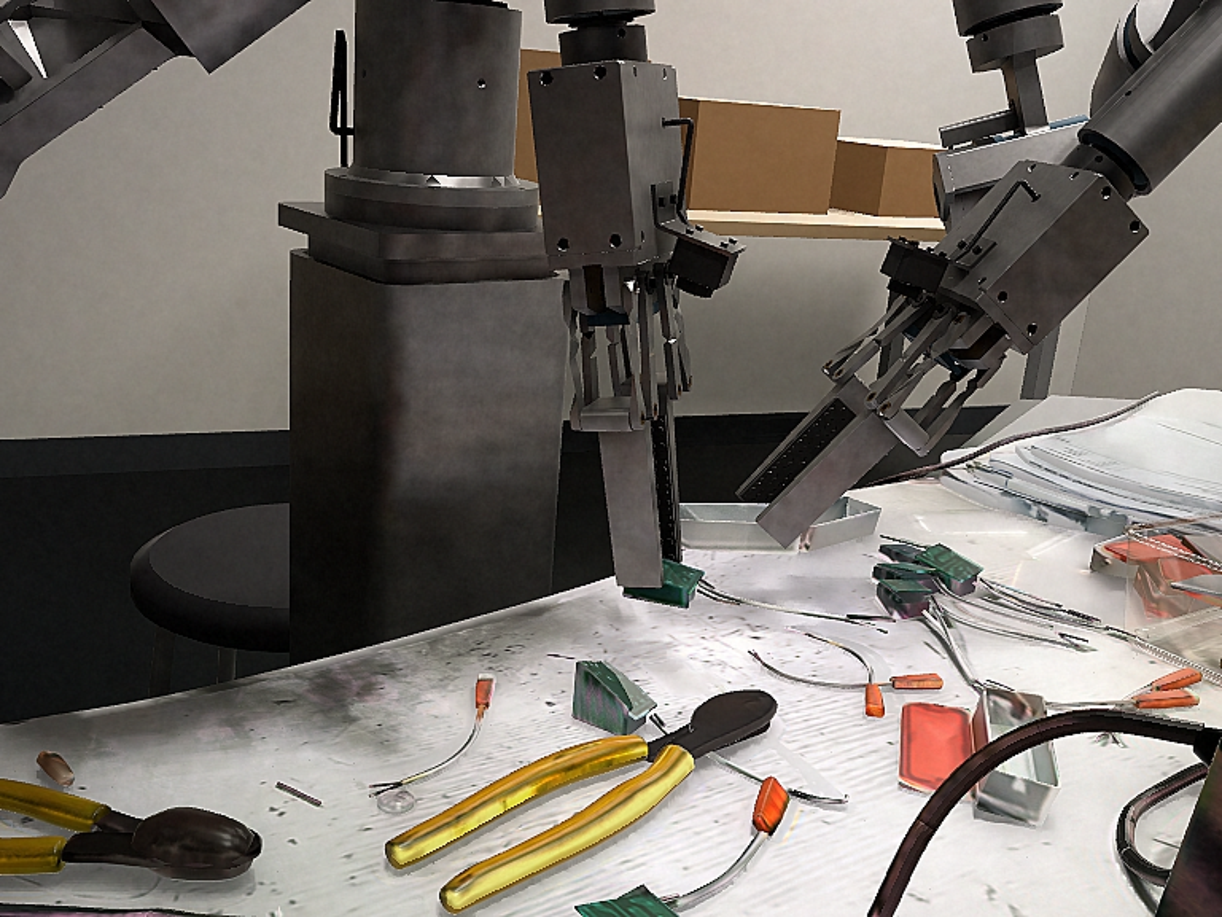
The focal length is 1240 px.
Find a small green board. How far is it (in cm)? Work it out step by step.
Position in the image: (626, 706)
Edge pixels: (574, 683), (647, 713)
Apparent span = √((647 - 574)² + (713 - 683)²) = 79 px
Actual span ≈ 3.4 cm
Depth = focal length × actual span / apparent span = 1240 × 3.4 / 79 = 53.4 cm
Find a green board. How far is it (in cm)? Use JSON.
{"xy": [677, 594], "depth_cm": 57.5}
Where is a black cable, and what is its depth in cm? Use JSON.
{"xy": [1146, 721], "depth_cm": 31.2}
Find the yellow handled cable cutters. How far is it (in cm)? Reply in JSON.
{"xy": [754, 706], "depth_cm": 53.7}
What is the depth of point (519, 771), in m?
0.469
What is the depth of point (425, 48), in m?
0.717
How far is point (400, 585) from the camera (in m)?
0.772
